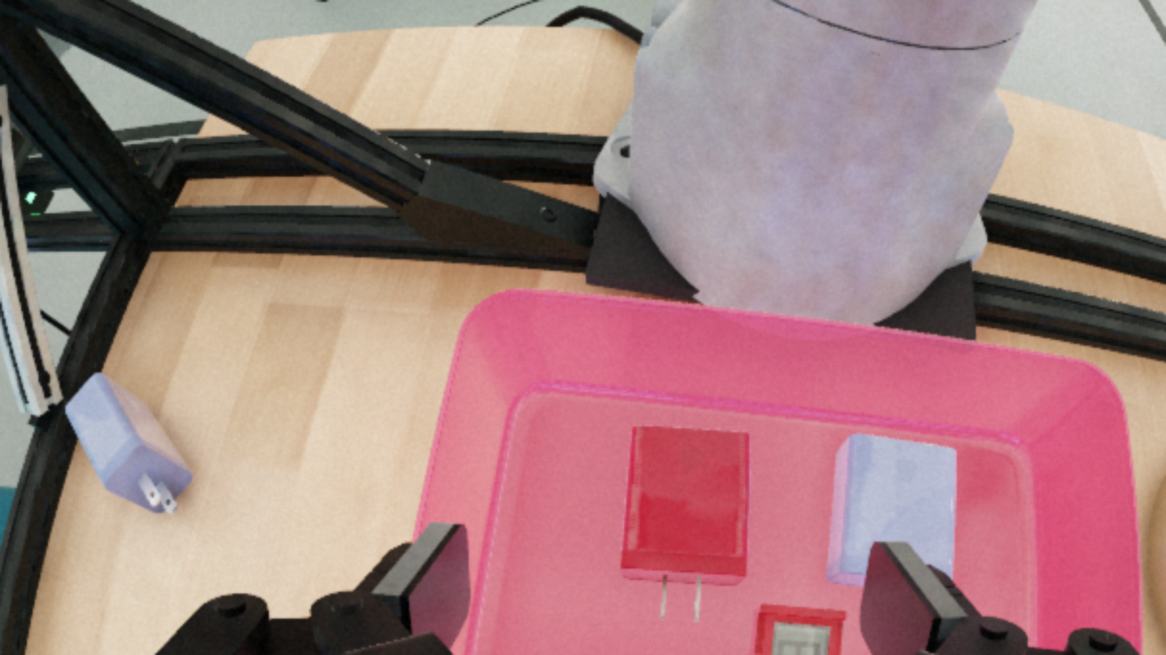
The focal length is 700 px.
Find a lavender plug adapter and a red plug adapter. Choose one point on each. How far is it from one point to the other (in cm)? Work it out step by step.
Lavender plug adapter: pixel (121, 446), depth ≈ 25.1 cm
Red plug adapter: pixel (704, 500), depth ≈ 25.7 cm
Difference across the image ≈ 24.8 cm
Depth difference = 25.7 − 25.1 = 0.6 cm
Straight-line distance = √(difference across the image² + depth difference²) = √(24.8² + 0.6²) = 24.8 cm
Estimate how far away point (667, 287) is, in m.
0.286
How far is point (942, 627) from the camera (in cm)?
10.5
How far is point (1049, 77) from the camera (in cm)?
148.9
